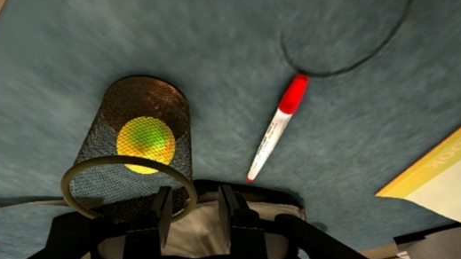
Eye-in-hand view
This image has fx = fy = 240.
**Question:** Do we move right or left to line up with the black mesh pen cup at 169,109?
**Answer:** left

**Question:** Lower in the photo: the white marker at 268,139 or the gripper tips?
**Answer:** the gripper tips

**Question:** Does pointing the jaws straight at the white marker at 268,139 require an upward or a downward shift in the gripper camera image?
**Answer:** up

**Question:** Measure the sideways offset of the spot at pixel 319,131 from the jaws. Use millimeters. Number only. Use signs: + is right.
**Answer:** +130

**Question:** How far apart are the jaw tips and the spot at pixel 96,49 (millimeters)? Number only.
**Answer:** 135

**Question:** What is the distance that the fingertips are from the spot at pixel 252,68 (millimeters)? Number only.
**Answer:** 118

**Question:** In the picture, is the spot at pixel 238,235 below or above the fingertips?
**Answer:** below

